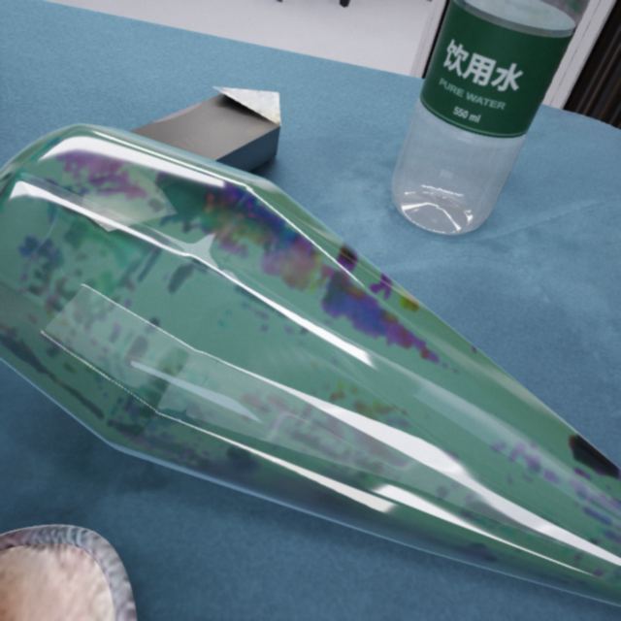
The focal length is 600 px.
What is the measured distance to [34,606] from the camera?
0.538 ft

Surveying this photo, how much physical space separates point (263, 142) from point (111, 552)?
0.240m

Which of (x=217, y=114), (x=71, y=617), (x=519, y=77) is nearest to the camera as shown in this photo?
(x=71, y=617)

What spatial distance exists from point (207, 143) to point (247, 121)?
0.119 feet

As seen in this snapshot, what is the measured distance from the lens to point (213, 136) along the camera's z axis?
309 mm

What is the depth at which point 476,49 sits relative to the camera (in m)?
0.284

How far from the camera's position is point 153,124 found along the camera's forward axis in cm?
30.6

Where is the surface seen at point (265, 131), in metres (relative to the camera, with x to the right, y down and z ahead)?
(-0.024, -0.097, 0.324)

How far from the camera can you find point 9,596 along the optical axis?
169mm

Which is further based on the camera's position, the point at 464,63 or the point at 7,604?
the point at 464,63

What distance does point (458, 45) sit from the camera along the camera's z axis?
290 mm

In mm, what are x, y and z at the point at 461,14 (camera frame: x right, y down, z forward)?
(72, -141, 284)

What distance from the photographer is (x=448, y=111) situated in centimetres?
30.7

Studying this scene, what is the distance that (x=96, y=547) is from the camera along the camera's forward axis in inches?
6.11

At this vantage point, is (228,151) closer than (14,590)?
No

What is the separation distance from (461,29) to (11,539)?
281mm

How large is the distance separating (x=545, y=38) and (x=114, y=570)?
0.910 feet
